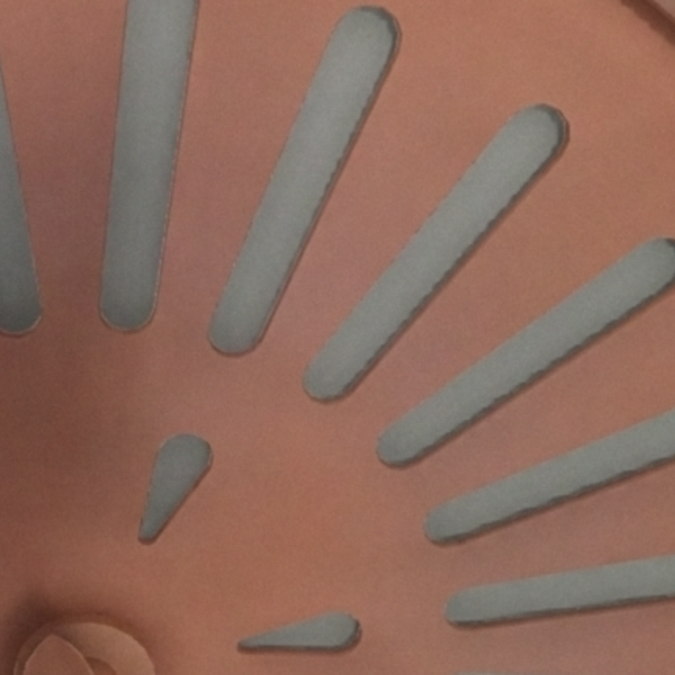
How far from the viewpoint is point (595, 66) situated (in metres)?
0.119

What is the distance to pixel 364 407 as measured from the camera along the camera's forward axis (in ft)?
0.418

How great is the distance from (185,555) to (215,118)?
1.59 inches

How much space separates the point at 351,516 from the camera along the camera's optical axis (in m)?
0.131

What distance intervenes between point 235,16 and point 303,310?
0.025m

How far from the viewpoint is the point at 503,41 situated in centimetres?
11.7

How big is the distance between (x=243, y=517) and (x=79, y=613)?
18 millimetres

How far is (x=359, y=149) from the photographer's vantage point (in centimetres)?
11.8

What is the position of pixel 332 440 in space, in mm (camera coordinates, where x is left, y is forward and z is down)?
(0, 128, 9)

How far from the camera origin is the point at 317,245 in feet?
0.396

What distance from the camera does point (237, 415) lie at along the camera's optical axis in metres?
0.126

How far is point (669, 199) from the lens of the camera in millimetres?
124

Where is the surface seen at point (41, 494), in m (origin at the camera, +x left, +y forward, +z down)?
(0.026, 0.126, 0.014)

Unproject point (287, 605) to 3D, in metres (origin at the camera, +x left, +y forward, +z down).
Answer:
(0.005, 0.134, 0.025)

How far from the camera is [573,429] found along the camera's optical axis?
0.431ft
